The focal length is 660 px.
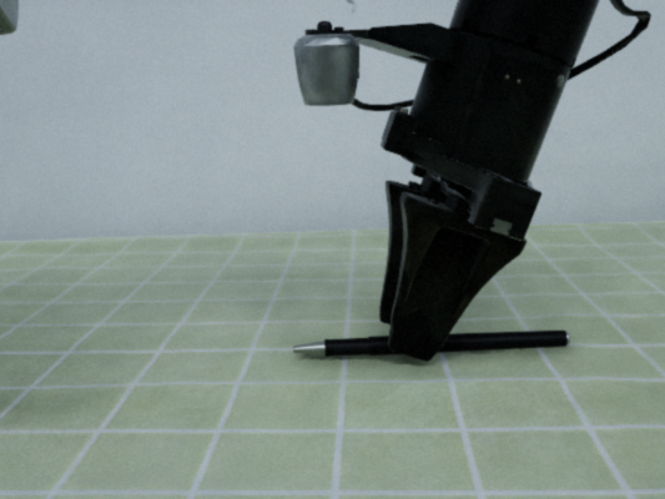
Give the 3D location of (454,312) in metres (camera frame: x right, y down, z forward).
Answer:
(0.055, 0.028, 0.294)

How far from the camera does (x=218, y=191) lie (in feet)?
1.88

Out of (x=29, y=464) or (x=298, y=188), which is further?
(x=298, y=188)

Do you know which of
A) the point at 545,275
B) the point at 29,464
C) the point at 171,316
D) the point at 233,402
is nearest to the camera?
the point at 29,464

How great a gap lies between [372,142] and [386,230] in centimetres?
7.5

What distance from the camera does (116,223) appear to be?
58.3 cm

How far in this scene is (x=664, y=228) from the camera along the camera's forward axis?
0.54 m

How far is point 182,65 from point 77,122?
10.4 cm

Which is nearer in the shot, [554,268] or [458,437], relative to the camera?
[458,437]

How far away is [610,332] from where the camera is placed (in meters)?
0.34

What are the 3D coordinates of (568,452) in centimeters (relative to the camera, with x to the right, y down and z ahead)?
(8.4, 7.2, 23.3)

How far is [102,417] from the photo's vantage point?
270mm

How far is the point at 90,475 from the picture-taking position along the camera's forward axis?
0.23m

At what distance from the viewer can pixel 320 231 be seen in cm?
56.8

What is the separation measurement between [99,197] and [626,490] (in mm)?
489

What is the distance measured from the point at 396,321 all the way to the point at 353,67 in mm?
115

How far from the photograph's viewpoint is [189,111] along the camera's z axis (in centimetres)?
55.7
